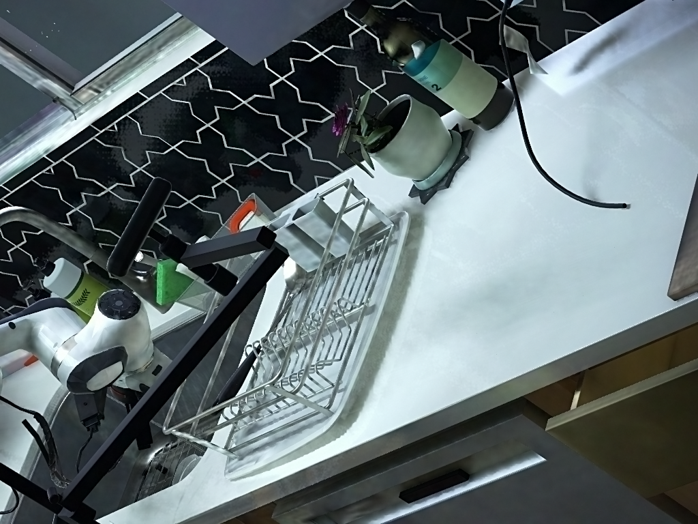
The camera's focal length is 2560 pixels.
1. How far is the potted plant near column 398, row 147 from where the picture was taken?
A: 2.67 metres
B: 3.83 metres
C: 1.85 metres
B
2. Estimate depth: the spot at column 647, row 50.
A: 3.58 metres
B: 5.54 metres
A
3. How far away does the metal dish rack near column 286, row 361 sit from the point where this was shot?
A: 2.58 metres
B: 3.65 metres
B
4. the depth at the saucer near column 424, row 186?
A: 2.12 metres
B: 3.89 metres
B
